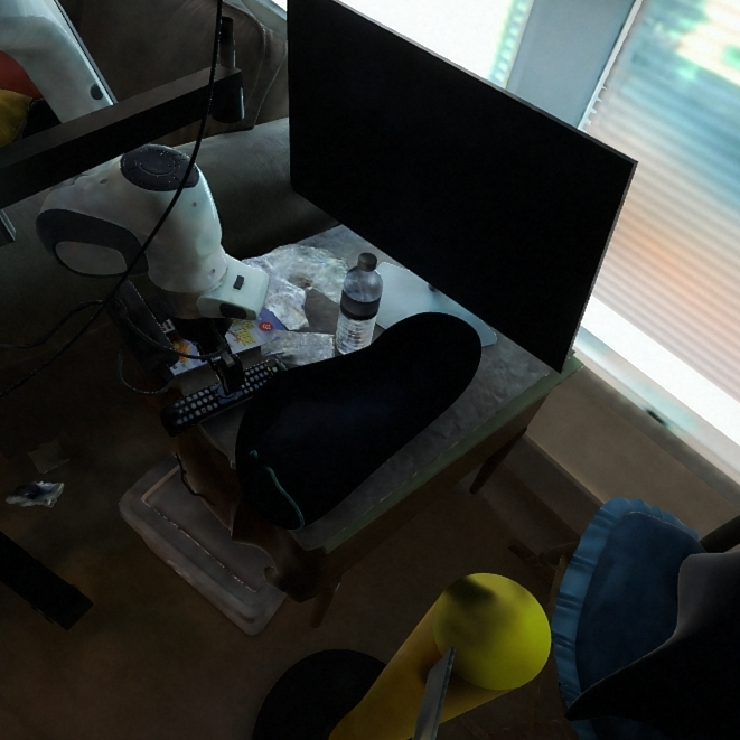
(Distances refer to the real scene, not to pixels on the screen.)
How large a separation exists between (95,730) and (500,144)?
4.041ft

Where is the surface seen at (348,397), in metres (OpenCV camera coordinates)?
(-0.027, 0.036, 0.682)

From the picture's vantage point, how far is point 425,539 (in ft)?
4.44

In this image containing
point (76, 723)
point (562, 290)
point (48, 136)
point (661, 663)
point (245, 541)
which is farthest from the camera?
point (76, 723)

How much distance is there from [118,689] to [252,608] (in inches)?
12.82

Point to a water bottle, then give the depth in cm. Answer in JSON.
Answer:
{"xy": [357, 307], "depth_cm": 84.9}

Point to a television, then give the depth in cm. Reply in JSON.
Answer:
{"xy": [504, 167], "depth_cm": 70.0}

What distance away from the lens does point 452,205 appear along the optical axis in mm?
799

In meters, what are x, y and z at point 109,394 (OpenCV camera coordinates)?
(-0.650, 0.062, 1.337)

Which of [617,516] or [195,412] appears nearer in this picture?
[195,412]

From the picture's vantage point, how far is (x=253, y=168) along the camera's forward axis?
101.0 cm

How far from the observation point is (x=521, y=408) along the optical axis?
3.133ft

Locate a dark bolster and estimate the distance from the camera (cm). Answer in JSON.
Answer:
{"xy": [334, 417], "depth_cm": 65.7}

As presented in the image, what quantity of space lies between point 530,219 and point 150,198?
469mm

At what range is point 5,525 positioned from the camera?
1218 millimetres

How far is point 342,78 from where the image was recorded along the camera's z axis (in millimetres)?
809

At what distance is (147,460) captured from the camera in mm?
1373

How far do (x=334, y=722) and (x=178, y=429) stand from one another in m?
0.69

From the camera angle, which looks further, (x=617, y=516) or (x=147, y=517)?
(x=147, y=517)

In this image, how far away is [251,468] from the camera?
0.64 meters

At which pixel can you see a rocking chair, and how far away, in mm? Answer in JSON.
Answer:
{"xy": [540, 730], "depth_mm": 913}
